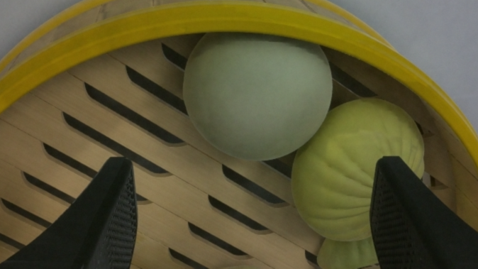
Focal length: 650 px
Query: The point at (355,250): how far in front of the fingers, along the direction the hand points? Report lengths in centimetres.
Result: ~5.1 centimetres
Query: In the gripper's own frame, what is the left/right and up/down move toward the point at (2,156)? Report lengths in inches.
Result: 3.6 inches left, 1.1 inches down
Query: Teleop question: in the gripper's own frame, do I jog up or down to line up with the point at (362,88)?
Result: down
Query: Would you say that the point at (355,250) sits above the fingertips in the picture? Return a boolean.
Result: false
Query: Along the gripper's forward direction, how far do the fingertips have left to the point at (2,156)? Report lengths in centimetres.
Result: ~5.8 centimetres
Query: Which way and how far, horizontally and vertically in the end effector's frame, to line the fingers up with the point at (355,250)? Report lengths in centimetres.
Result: 4.2 centimetres right, 6.9 centimetres down
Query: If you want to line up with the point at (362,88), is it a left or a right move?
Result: right
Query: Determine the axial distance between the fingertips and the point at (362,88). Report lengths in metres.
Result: ~0.103 metres
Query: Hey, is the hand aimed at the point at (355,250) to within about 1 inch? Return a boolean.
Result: false
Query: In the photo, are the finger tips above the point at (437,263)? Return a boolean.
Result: true
